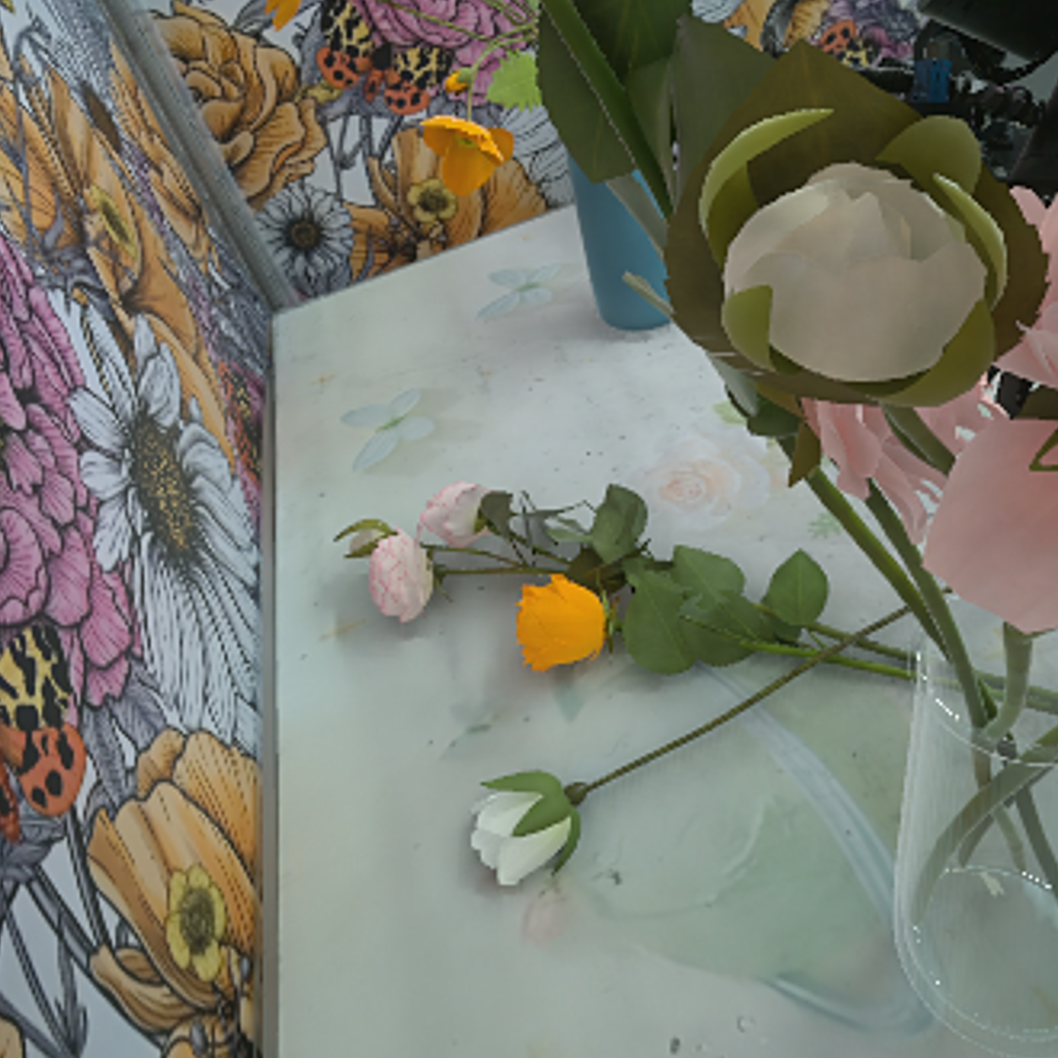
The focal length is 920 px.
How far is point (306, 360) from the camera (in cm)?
100.9
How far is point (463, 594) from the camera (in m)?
0.657
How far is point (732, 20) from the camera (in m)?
1.127
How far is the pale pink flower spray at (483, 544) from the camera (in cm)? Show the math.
Real size ≈ 19.4 cm
Endpoints: (368, 559), (647, 524)
Size in pixels = sqrt((647 - 368)^2 + (559 - 524)^2) = 281 px
Depth = focal length * real size / size in pixels = 920 * 19.4 / 281 = 63.5 cm
